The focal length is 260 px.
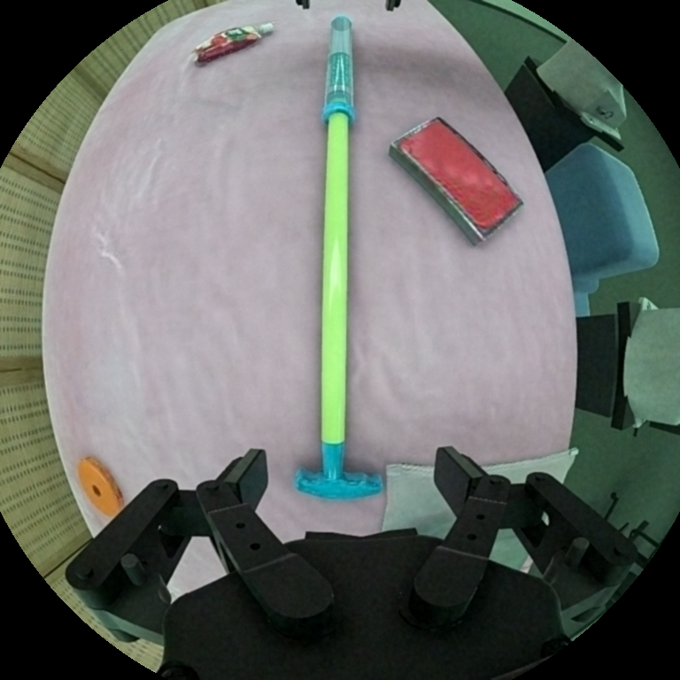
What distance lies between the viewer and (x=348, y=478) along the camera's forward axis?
197mm

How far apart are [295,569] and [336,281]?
17.4 cm

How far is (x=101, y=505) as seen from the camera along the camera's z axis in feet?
0.641

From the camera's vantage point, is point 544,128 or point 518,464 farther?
point 544,128

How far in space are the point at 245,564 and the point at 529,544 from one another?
91mm

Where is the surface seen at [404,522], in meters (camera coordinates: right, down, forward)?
(0.060, 0.171, 0.199)

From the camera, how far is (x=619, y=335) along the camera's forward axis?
20.6 centimetres

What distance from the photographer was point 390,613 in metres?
0.030

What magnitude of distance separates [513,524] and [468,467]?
32mm

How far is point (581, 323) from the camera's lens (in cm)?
27.6

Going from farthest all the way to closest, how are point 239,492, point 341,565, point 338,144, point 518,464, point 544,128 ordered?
point 544,128, point 518,464, point 338,144, point 239,492, point 341,565

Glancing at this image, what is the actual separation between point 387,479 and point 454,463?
13.0cm

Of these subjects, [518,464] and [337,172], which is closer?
[337,172]

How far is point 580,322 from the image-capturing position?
0.278 m

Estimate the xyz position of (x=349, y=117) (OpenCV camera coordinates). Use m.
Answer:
(0.009, -0.213, 0.187)

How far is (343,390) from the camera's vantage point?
192 millimetres

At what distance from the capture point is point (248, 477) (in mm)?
91
